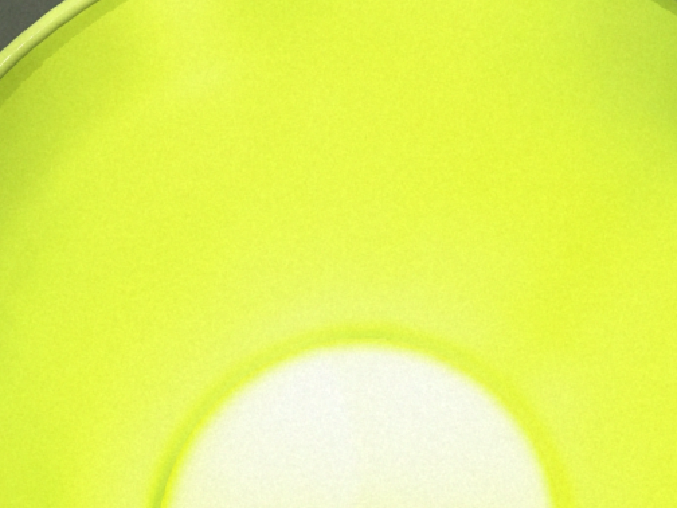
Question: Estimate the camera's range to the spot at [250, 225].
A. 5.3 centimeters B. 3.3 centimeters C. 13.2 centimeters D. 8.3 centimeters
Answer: C. 13.2 centimeters

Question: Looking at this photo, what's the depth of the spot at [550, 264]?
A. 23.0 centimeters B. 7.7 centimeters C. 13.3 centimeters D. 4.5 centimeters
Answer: C. 13.3 centimeters

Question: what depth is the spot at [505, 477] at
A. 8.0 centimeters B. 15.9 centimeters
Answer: B. 15.9 centimeters

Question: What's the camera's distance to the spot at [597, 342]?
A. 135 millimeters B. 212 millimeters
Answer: A. 135 millimeters

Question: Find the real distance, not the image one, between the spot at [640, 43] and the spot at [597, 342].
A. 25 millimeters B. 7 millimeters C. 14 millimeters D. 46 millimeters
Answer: D. 46 millimeters

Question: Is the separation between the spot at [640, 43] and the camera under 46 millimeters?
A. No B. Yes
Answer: A. No

